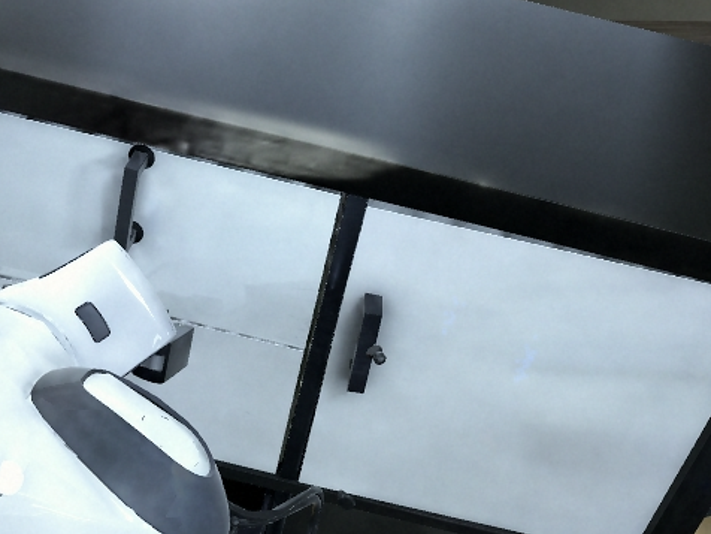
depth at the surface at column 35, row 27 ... 0.847 m.
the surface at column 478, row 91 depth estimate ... 0.915 m.
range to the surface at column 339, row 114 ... 0.834 m.
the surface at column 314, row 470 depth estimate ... 1.004 m.
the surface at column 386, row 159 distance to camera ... 0.794 m.
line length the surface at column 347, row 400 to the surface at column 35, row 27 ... 0.412 m.
